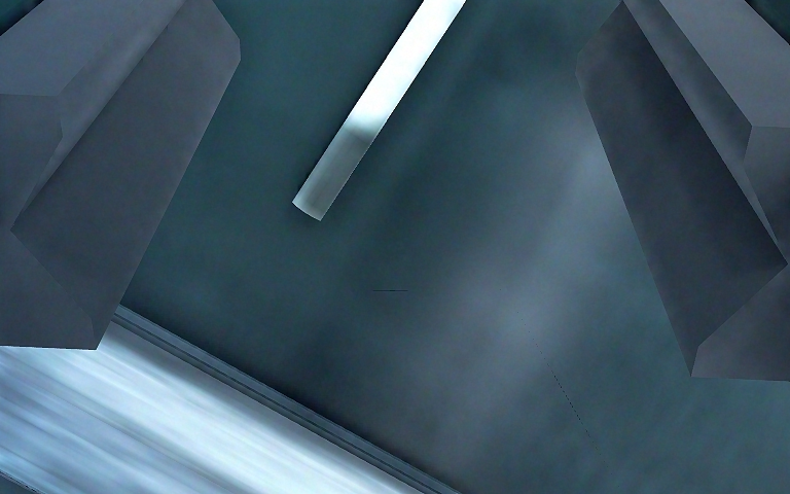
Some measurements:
Q: how much to nudge the hand left or right for the thin white tube near (441, 13)
Use cm. Positive means right.
A: 0.4
Q: how much to nudge the hand left or right for point (523, 167)
Use cm. Use signs: + is right.
A: 1.6
Q: how much to nudge the hand left or right for point (559, 42)
Use cm. Count right as positive.
A: 2.1
Q: how much to nudge the hand left or right for point (563, 44)
Use cm. Use signs: + is right.
A: 2.1
